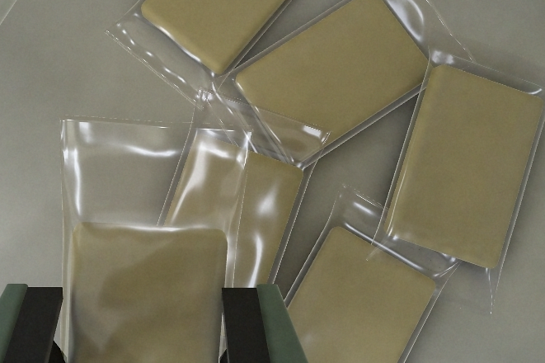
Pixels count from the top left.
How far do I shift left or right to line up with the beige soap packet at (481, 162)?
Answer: Right 96 mm.
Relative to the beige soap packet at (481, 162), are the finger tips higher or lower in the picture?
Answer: Lower.
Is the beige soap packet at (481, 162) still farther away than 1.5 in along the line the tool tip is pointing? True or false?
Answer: True.
